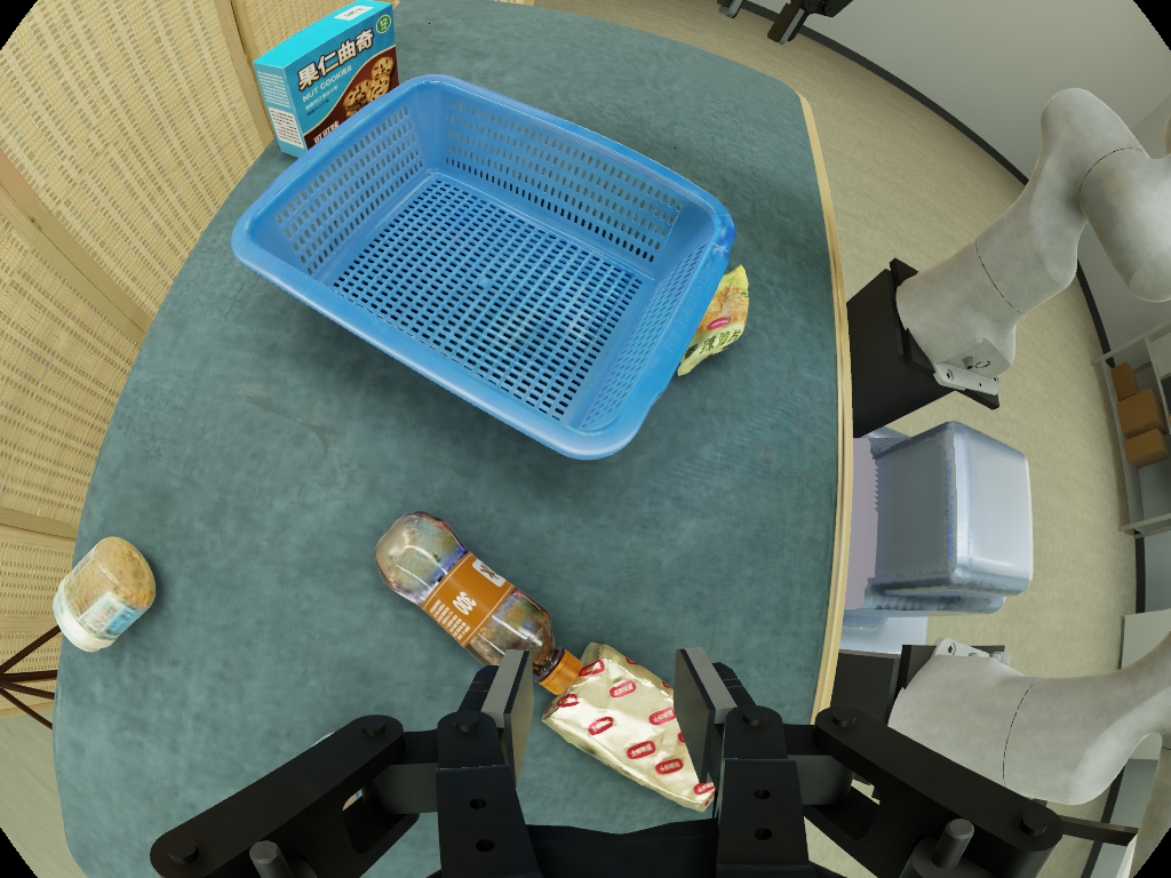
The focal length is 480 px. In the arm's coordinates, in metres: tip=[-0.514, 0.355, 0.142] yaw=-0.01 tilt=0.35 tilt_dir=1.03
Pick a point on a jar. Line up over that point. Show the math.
Jar: at (103, 597)
Spot straight below the gripper: (541, 628)
Error right in the picture ≈ -0.343 m
Error up in the picture ≈ -0.020 m (as if seen from straight overhead; perspective puts the point's pixel above the landing spot)
Picture right, in the arm's axes = (cos(yaw), sin(yaw)) = (cos(-0.01), sin(-0.01)) = (1.000, -0.010)
Picture up, in the arm's axes = (-sin(yaw), cos(yaw)) = (0.010, 1.000)
Move = error right × picture right + error up × picture up = -0.343 × (1.000, -0.010) + (-0.020) × (0.010, 1.000) = (-0.343, -0.017) m
New position = tip + move = (-0.514, 0.355) + (-0.343, -0.017) = (-0.857, 0.338) m
Length of the move = √((-0.343)² + (-0.017)²) = 0.343 m
Lined up already (within 0.02 m)? 0.343 ≥ 0.02, so no
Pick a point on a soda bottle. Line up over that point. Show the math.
Soda bottle: at (494, 617)
Spot straight below the gripper: (541, 628)
Error right in the picture ≈ -0.031 m
Error up in the picture ≈ 0.007 m
Picture right, in the arm's axes = (cos(yaw), sin(yaw)) = (cos(-0.01), sin(-0.01)) = (1.000, -0.010)
Picture up, in the arm's axes = (-sin(yaw), cos(yaw)) = (0.010, 1.000)
Move = error right × picture right + error up × picture up = -0.031 × (1.000, -0.010) + 0.007 × (0.010, 1.000) = (-0.031, 0.007) m
New position = tip + move = (-0.514, 0.355) + (-0.031, 0.007) = (-0.545, 0.362) m
Length of the move = √((-0.031)² + 0.007²) = 0.032 m
Lined up already (within 0.02 m)? 0.032 ≥ 0.02, so no
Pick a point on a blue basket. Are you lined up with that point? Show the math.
Blue basket: at (705, 250)
Spot straight below the gripper: (541, 628)
Error right in the picture ≈ 0.116 m
Error up in the picture ≈ 0.279 m
Picture right, in the arm's axes = (cos(yaw), sin(yaw)) = (cos(-0.01), sin(-0.01)) = (1.000, -0.010)
Picture up, in the arm's axes = (-sin(yaw), cos(yaw)) = (0.010, 1.000)
Move = error right × picture right + error up × picture up = 0.116 × (1.000, -0.010) + 0.279 × (0.010, 1.000) = (0.119, 0.278) m
New position = tip + move = (-0.514, 0.355) + (0.119, 0.278) = (-0.395, 0.633) m
Length of the move = √(0.119² + 0.278²) = 0.302 m
Lined up (within 0.02 m)? 0.302 ≥ 0.02, so no
